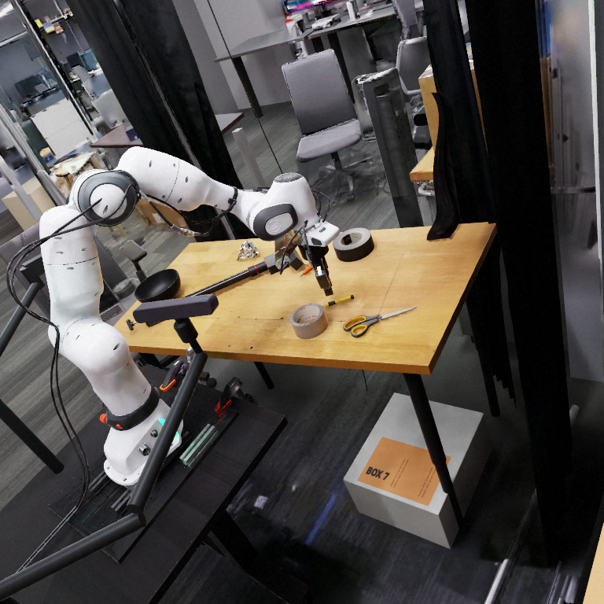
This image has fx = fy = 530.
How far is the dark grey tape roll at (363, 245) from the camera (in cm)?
168.5
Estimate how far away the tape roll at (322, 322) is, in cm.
145.4
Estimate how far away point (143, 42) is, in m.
1.895
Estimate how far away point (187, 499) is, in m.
1.257
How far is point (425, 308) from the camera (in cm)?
138.6
